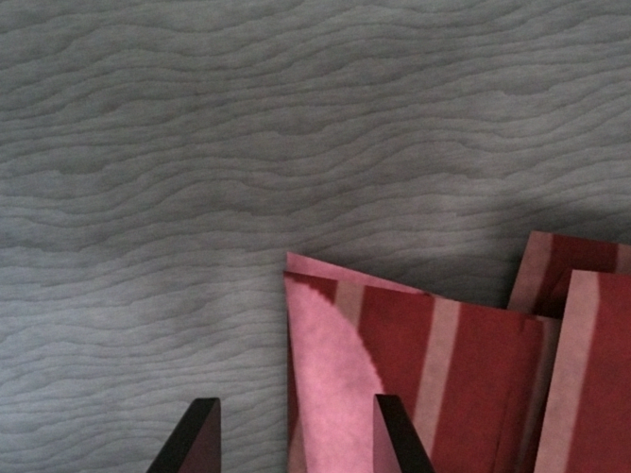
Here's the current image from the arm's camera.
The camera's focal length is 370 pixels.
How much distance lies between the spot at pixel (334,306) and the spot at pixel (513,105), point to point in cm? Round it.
Roughly 8 centimeters
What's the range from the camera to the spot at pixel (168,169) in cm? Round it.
Roughly 11 centimeters
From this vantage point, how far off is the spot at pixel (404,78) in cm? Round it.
Roughly 10 centimeters
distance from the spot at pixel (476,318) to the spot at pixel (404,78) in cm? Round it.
Roughly 7 centimeters
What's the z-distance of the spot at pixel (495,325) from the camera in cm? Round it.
Roughly 10 centimeters
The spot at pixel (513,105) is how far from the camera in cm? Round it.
Roughly 10 centimeters
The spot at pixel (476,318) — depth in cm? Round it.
Roughly 10 centimeters
